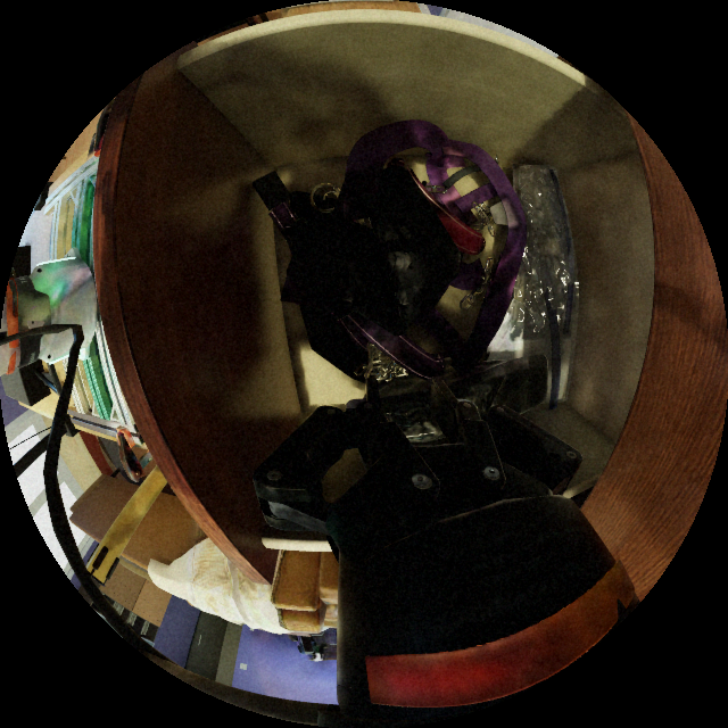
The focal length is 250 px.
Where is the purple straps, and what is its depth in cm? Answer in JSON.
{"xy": [411, 355], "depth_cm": 20.6}
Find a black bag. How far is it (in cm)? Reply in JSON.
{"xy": [403, 206], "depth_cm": 15.1}
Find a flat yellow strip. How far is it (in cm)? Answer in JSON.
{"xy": [140, 505], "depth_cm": 42.6}
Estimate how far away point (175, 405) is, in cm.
8.2
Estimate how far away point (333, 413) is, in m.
0.12
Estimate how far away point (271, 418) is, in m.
0.19
